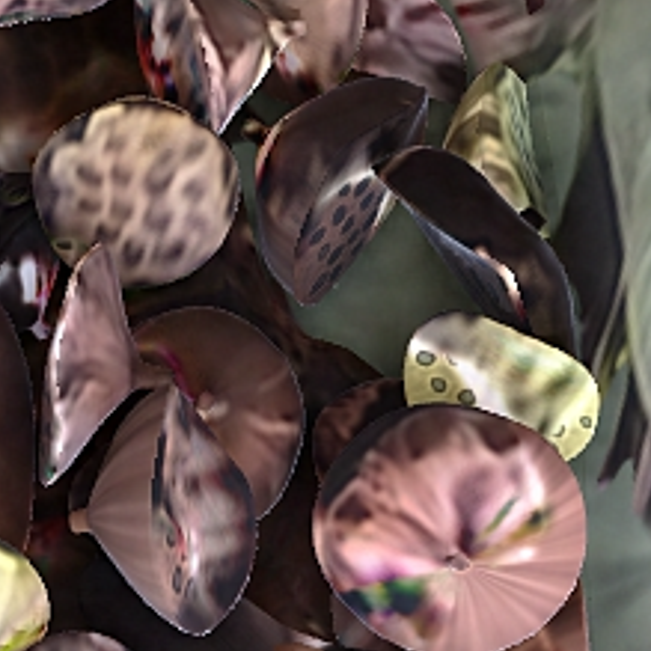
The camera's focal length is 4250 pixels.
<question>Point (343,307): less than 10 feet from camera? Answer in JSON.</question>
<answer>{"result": true}</answer>
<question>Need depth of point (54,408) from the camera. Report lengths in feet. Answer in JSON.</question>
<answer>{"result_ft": 6}</answer>
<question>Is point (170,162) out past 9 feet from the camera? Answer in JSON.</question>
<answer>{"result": false}</answer>
